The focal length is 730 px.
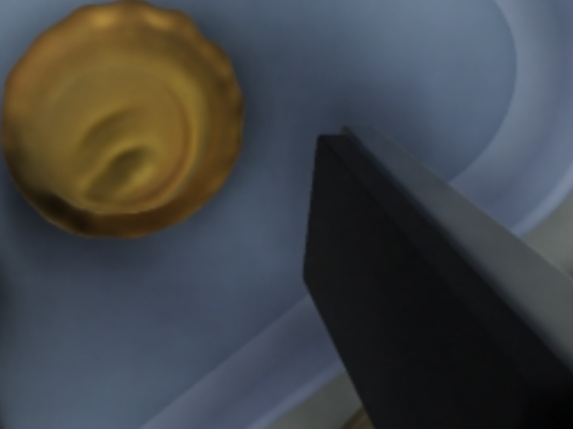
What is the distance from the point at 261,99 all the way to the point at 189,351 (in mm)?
52

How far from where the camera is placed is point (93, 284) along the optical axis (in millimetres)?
135

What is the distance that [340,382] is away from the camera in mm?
161

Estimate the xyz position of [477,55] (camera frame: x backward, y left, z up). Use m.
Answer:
(-0.132, -0.030, 0.027)

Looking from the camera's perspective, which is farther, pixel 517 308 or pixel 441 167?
pixel 441 167

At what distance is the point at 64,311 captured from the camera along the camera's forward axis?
13.6 centimetres

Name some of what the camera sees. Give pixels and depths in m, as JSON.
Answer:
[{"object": "yellow swirl cookie", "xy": [153, 113], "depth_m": 0.111}]

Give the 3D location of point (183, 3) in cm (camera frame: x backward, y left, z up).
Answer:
(-11.8, 1.7, 3.5)

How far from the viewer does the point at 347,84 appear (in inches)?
5.10

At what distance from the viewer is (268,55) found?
125 mm

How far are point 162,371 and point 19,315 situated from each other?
0.03 metres

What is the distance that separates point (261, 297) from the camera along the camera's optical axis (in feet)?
0.47

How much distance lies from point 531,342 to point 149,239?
93 mm

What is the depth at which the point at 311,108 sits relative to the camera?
130 mm

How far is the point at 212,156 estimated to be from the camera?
0.12 metres
